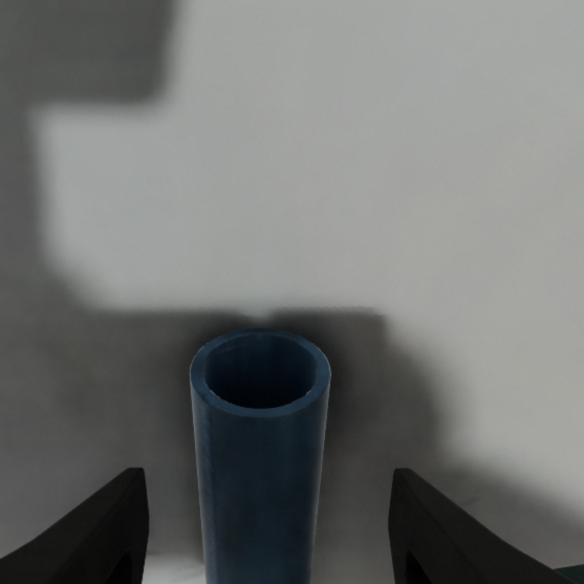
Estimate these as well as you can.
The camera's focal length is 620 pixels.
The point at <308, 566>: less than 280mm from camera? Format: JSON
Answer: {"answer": true}
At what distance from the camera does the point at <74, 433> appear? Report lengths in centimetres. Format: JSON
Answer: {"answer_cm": 12}
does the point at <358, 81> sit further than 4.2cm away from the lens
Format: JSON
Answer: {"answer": true}
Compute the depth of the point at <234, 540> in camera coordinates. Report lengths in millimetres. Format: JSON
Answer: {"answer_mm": 108}
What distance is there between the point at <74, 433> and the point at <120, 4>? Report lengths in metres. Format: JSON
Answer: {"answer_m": 0.08}
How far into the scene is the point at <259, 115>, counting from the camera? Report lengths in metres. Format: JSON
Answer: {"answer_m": 0.09}
